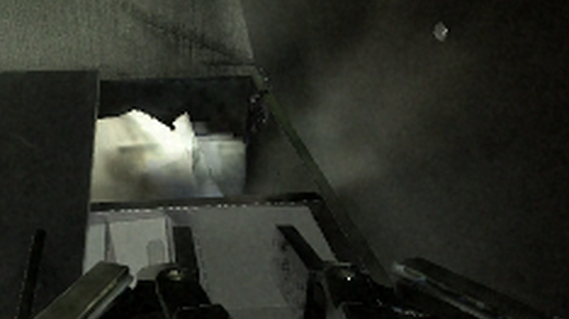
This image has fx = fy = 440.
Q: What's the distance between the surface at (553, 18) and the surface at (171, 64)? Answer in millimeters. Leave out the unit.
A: 817
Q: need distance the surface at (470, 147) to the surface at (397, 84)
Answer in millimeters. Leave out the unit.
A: 73
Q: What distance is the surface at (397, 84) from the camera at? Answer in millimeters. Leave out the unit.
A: 310
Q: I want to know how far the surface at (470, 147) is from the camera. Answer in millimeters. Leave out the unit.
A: 254
